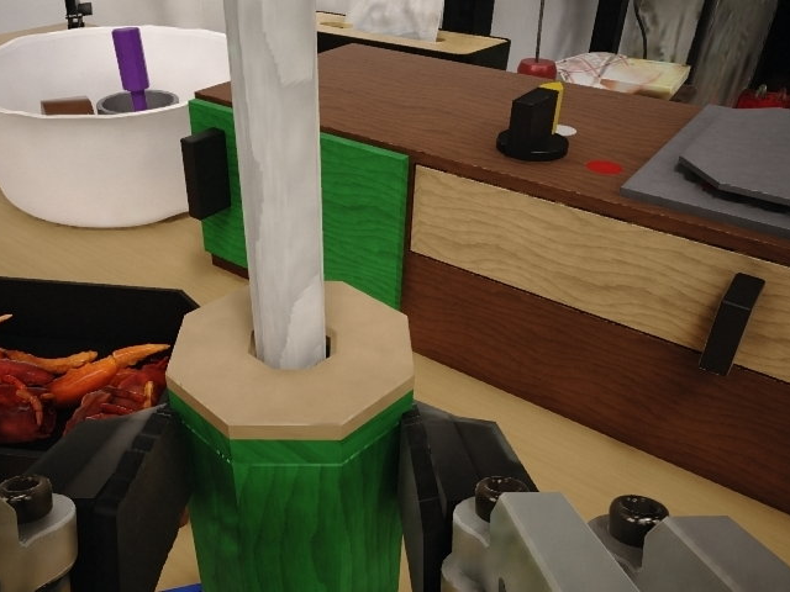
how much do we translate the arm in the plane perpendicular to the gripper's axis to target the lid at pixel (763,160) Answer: 177 millimetres right / 52 millimetres up
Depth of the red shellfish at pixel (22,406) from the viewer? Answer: 292 millimetres
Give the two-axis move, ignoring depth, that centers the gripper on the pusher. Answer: 133 millimetres left / 118 millimetres up
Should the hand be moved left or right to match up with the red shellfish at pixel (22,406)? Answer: left
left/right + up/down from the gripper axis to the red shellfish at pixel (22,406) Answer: 124 millimetres left / 48 millimetres down
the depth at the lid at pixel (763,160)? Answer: 284 millimetres
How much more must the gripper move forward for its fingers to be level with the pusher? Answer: 369 millimetres
